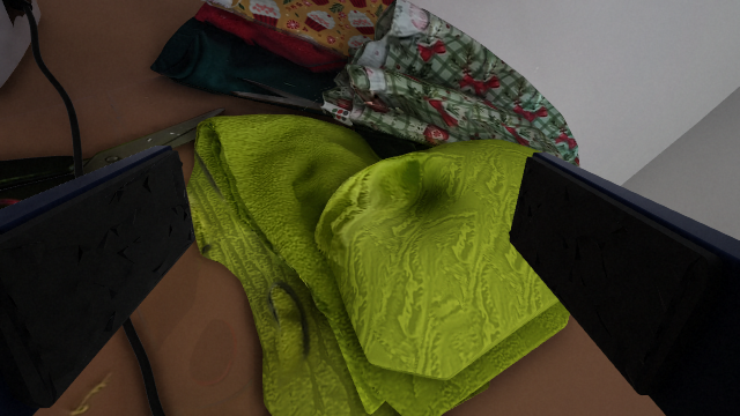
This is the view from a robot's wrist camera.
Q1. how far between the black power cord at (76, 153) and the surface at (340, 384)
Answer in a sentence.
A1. They're about 21.7 cm apart.

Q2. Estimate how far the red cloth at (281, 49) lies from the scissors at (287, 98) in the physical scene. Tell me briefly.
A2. Approximately 6.3 cm.

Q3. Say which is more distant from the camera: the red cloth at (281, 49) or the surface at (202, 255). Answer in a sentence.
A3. The red cloth at (281, 49) is farther.

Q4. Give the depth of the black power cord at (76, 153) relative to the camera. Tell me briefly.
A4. 21.8 cm or so.

